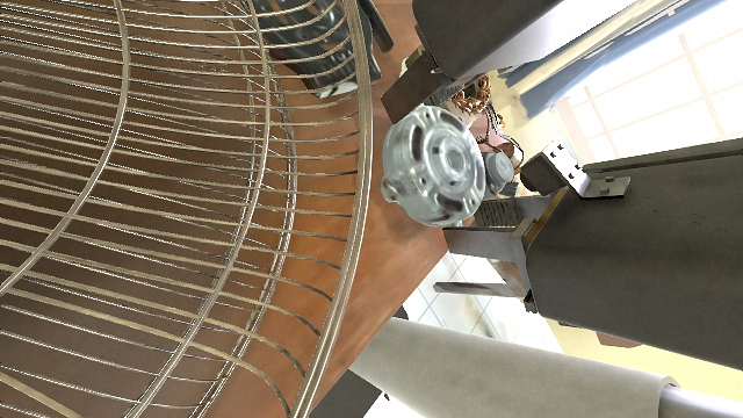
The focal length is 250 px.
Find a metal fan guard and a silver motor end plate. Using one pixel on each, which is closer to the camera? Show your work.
Metal fan guard: at (353, 239), depth ≈ 10.3 cm
Silver motor end plate: at (442, 155), depth ≈ 20.2 cm
Compare the depths: 10.3 < 20.2
Closer to the camera: metal fan guard
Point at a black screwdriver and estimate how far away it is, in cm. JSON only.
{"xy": [383, 41], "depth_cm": 29.8}
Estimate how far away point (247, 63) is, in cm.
13.1
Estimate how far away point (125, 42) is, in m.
0.111
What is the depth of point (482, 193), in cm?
22.8
